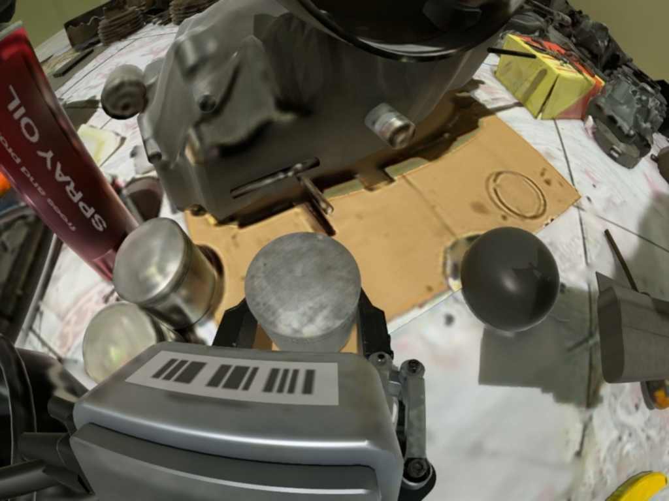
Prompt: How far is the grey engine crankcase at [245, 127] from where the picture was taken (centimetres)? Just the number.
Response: 15.4

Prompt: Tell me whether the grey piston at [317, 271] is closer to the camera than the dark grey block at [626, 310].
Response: No

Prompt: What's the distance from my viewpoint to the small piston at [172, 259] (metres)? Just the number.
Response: 0.164

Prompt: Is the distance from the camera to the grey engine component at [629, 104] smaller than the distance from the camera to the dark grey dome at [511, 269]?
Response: No

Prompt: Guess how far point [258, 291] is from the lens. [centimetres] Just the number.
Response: 13.5

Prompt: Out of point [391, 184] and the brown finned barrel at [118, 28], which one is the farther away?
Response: brown finned barrel at [118, 28]

